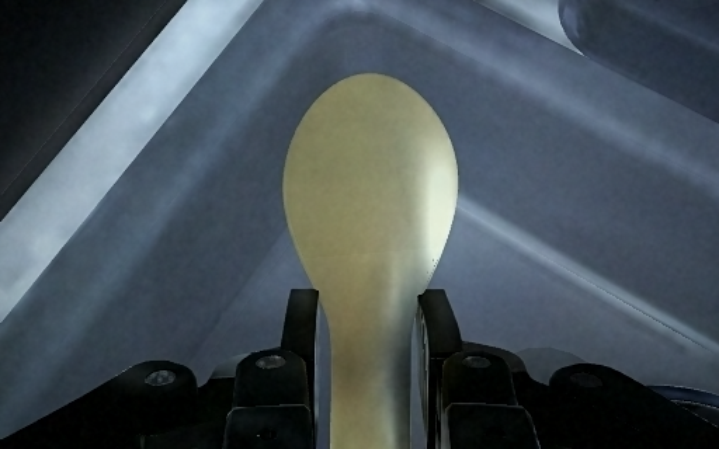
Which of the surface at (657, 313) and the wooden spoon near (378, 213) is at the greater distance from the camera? Looks like the surface at (657, 313).
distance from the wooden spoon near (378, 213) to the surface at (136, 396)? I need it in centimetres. My estimate is 7.5cm.
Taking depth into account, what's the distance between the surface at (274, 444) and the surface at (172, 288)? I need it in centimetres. I'd say 9.6cm.
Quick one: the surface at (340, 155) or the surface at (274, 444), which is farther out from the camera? The surface at (340, 155), I'd say.
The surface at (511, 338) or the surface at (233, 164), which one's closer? That would be the surface at (233, 164).
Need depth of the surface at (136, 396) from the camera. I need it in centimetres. About 11.9cm from the camera.
